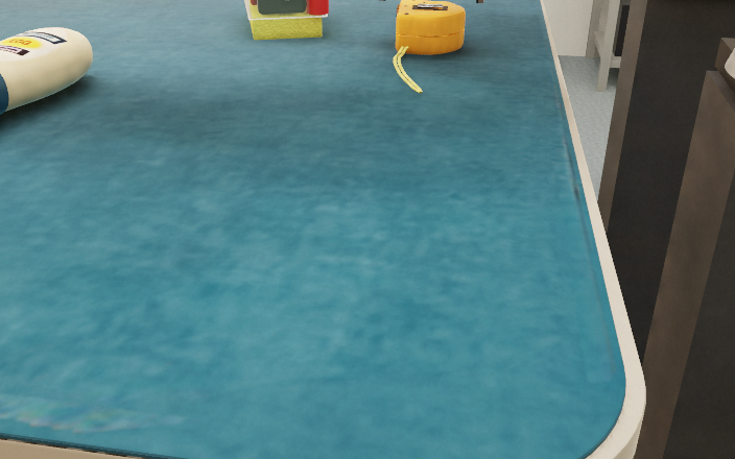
> Which is nearer in depth, the point at (70, 296) or the yellow sponge block @ (309, 28)? Tell me briefly.
The point at (70, 296).
> Is it the yellow tape measure @ (424, 38) or the point at (142, 188) that's closer to the camera? Tell me briefly.
the point at (142, 188)
> What's the depth of the point at (692, 283) in this frame? (Unit: metres) Tell me briefly.
Roughly 0.697 m.
> How far does the camera sit from the point at (522, 388)? (Unit: metres) Tell me briefly.
The point at (522, 388) sits about 0.330 m away.
> What's the depth of the point at (260, 110) in this frame? (Unit: metres) Tell me briefly.
Depth: 0.608 m.
> distance from camera to the point at (459, 40)? (Unit: metres) Tell me briefly.
That's 0.744 m.
